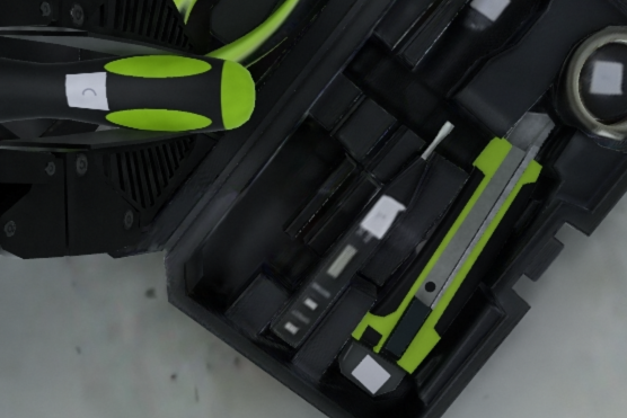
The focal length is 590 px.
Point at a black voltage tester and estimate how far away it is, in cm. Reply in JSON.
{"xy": [300, 312], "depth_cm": 27.7}
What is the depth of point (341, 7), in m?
0.261
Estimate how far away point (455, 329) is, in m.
0.298
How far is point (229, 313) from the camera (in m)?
0.279
